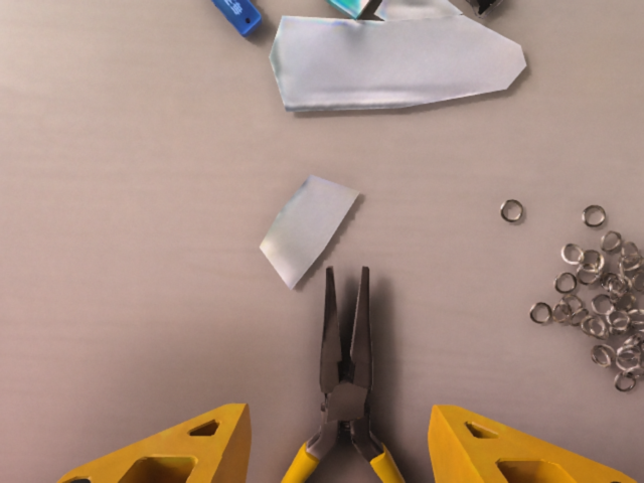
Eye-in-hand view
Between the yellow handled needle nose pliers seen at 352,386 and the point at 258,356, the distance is 3.5 cm.
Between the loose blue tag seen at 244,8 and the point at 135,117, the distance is 5.0 cm.
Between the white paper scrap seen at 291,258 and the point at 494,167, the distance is 7.4 cm.
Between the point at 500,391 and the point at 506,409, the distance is 0.7 cm.
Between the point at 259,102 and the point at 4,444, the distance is 15.4 cm.
